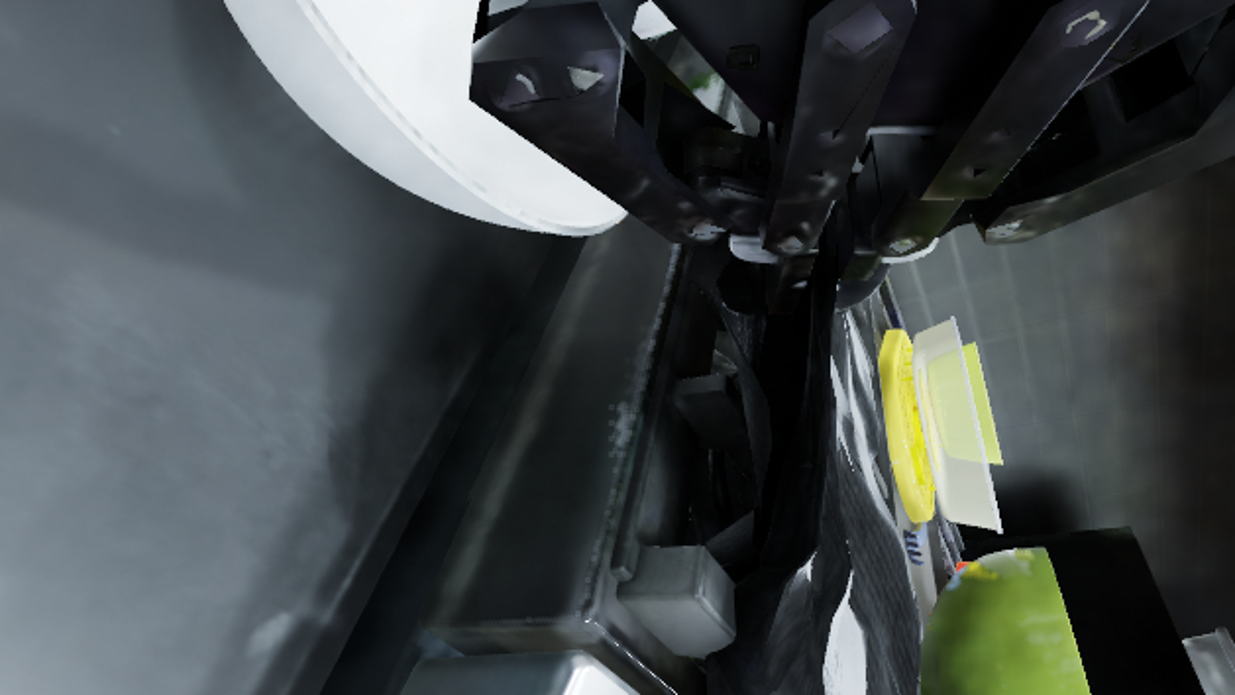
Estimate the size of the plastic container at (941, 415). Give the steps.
Real size ≈ 17.5 cm
Opposite edges: (926, 330), (970, 524)
Size in pixels = sqrt((970 - 926)^2 + (524 - 330)^2) = 199 px
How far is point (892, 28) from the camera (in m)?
0.069
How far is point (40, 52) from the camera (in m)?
0.139
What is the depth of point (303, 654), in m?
0.156
